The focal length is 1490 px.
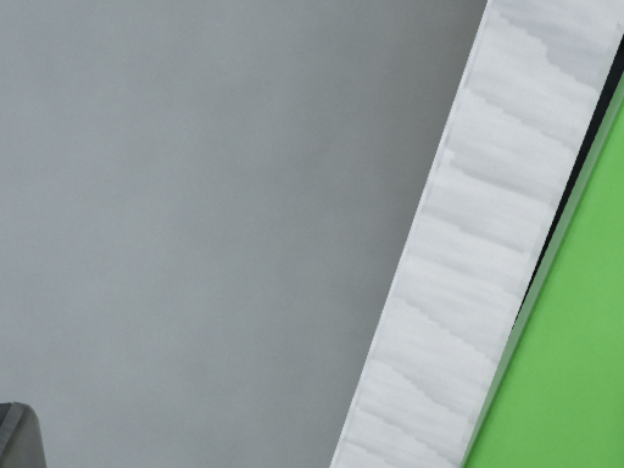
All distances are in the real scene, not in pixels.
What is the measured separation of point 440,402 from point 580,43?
0.03 meters

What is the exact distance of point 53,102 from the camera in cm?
21.6

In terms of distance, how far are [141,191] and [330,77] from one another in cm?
3.4

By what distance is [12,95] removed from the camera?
21.7 centimetres

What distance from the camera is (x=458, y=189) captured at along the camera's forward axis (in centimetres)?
12.0

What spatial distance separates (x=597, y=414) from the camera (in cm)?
12.7

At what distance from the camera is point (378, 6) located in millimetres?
203

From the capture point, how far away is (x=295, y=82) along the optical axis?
20.9cm

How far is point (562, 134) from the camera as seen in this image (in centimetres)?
11.7

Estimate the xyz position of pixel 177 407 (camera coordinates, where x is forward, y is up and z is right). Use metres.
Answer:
(0.231, -0.027, -0.021)

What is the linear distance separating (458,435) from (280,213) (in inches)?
3.63

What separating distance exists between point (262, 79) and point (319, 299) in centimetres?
3.4

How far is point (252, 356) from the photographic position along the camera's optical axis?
0.741 ft

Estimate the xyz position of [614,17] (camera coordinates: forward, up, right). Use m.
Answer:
(0.113, 0.016, 0.023)

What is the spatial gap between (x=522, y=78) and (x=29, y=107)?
116mm

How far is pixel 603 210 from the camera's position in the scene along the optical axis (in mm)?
120

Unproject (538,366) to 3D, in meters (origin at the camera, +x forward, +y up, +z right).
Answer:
(0.126, -0.011, 0.019)
